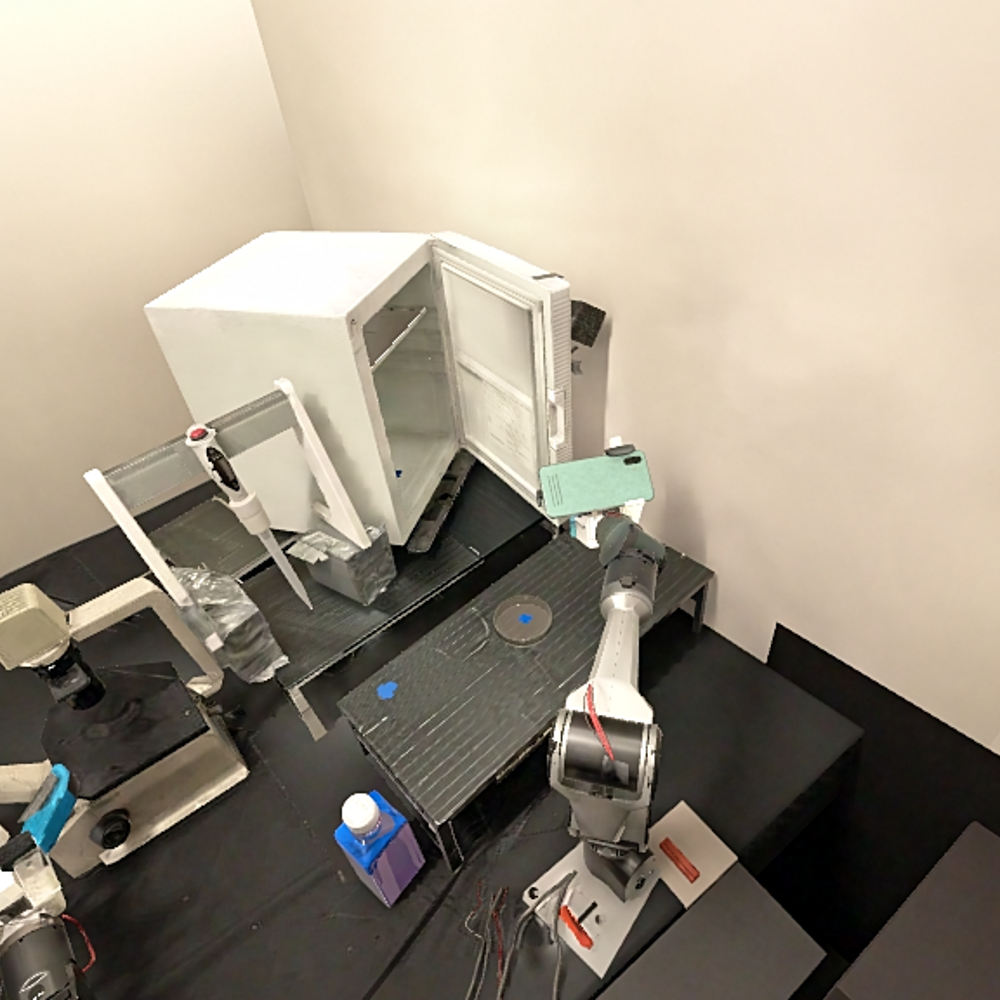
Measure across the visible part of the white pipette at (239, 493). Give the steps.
True span ≈ 17.2 cm
Endpoints: (192, 425), (266, 531)
Span in pixels = √((266 - 192)² + (531 - 425)²) = 129 px
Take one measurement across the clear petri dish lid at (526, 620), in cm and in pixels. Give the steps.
True span ≈ 9.4 cm
Endpoints: (493, 620), (553, 620)
Span in pixels = 553 - 493 = 60 px
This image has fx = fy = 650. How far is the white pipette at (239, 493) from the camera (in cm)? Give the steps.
Depth = focal length × true span / span in pixels = 650 × 17.2 / 129 = 86.7 cm
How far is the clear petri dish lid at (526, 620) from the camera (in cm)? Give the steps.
Depth = focal length × true span / span in pixels = 650 × 9.4 / 60 = 101.8 cm
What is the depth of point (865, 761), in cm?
103.7
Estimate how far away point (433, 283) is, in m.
1.145
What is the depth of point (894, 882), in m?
1.129
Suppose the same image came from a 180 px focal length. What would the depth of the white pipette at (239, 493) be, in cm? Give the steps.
Depth = focal length × true span / span in pixels = 180 × 17.2 / 129 = 24.0 cm
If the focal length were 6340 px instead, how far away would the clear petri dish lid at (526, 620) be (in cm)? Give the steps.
Depth = focal length × true span / span in pixels = 6340 × 9.4 / 60 = 993.3 cm
